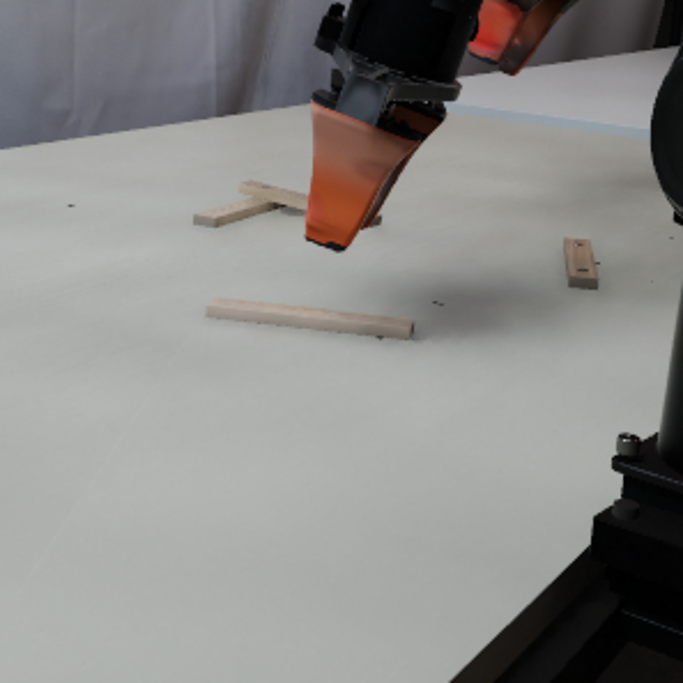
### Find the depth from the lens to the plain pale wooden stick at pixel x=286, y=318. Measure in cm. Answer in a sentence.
It's 72.2 centimeters away.

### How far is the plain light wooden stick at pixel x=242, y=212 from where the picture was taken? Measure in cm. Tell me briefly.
96.4 centimeters or so.

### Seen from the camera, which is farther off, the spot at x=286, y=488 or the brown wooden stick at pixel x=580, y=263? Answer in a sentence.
The farther one is the brown wooden stick at pixel x=580, y=263.

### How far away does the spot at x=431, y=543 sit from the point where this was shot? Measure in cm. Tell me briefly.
Roughly 48.3 centimeters from the viewpoint.

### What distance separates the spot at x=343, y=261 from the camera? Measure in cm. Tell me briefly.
86.9 centimeters.

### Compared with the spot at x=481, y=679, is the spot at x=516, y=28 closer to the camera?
no

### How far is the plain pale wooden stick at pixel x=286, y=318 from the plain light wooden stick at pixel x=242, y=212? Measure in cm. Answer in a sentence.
It comes to 25.7 centimeters.

